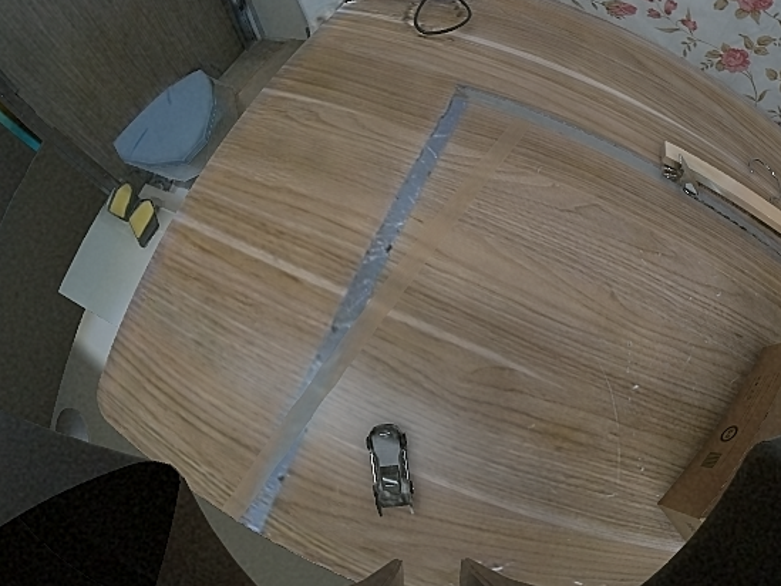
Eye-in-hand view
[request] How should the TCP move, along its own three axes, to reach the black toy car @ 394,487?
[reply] In the end effector's own frame, reaching the black toy car @ 394,487 takes a move of 23 millimeters left, 80 millimeters down and 137 millimeters forward.
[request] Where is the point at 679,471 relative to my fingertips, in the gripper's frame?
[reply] In the end effector's own frame, reaching the point at 679,471 takes a move of 230 millimeters right, 103 millimeters down and 147 millimeters forward.
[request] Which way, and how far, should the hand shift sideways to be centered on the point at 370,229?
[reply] Estimate: 47 millimeters left.
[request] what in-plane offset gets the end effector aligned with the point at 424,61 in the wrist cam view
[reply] That's 1 millimeter left and 288 millimeters up.
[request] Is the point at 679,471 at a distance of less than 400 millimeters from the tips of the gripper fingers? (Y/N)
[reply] Y.
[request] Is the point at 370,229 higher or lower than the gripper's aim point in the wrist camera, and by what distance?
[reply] About 96 millimeters up.
